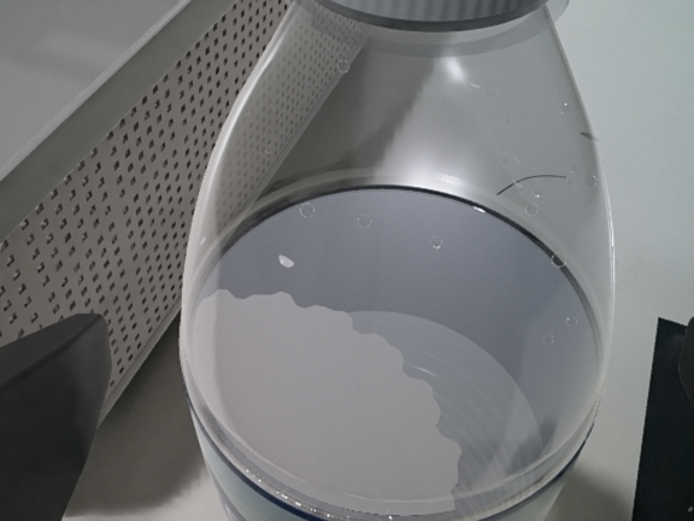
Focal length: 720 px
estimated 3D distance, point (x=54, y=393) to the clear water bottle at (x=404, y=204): 5.1 cm
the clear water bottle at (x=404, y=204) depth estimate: 6.9 cm
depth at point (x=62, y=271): 19.0 cm
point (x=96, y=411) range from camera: 10.2 cm
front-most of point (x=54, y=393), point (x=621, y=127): Point (x=54, y=393)
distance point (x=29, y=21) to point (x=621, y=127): 34.2 cm
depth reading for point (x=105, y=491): 23.6 cm
